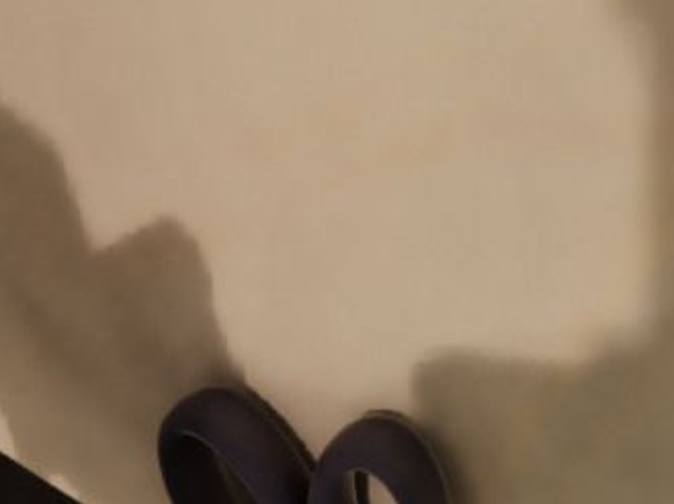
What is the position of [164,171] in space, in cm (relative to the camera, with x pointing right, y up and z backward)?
(-4.3, 2.2, -15.3)

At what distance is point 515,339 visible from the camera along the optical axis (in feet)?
0.386

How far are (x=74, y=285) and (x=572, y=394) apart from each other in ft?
0.482

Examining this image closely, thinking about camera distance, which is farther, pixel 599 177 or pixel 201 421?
pixel 201 421

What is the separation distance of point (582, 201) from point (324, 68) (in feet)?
0.213

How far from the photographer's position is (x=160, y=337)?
0.171 meters

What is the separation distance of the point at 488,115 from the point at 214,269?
8.6 cm

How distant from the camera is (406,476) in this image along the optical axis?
0.125m

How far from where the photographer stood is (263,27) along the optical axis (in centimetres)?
12.7

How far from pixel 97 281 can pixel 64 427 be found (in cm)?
5.8

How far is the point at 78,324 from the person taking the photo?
0.186 metres

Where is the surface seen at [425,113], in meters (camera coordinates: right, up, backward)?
(0.020, 0.030, -0.113)

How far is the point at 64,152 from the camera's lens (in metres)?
0.168

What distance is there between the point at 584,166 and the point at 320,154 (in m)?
0.061

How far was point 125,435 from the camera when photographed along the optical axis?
19.1 cm

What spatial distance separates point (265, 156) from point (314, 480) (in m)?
0.079

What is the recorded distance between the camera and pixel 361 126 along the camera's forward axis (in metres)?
0.121

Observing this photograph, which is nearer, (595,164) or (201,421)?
(595,164)

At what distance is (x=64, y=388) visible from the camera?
0.198 m

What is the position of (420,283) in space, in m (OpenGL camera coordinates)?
(0.021, -0.007, -0.125)
